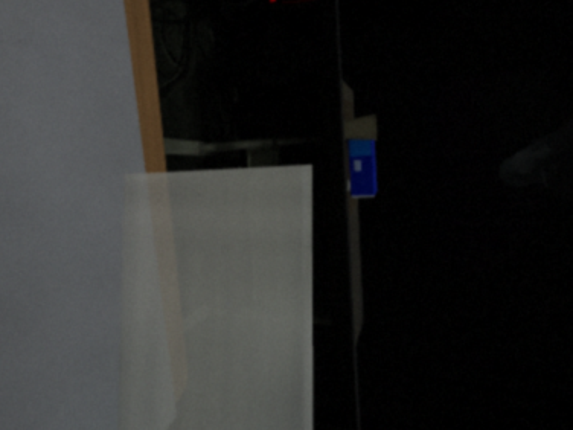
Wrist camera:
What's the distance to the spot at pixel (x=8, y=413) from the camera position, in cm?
Around 26.4 centimeters
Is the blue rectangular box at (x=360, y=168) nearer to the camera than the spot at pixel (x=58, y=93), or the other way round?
The spot at pixel (x=58, y=93)
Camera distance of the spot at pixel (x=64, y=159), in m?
Around 0.305 meters
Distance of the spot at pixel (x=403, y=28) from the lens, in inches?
Around 69.7 inches
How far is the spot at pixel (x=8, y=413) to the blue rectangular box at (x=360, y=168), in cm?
Around 123.6 centimeters
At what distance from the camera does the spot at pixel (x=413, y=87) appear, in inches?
Around 74.1 inches
